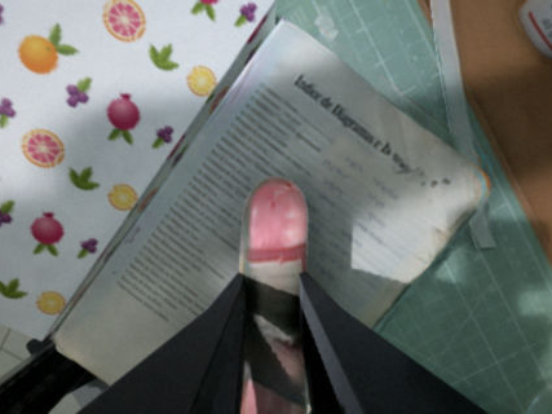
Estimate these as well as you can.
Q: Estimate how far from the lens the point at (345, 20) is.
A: about 19.6 cm
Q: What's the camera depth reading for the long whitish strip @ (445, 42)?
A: about 19.9 cm
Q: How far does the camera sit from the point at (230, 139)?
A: about 14.5 cm
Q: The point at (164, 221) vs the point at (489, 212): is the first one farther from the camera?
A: no
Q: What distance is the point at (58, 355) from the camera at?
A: about 58.8 cm
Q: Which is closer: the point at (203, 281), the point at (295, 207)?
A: the point at (295, 207)
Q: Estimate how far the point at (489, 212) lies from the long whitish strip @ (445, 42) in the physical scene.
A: about 12.0 cm
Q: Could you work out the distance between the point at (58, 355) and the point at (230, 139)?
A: about 72.0 cm
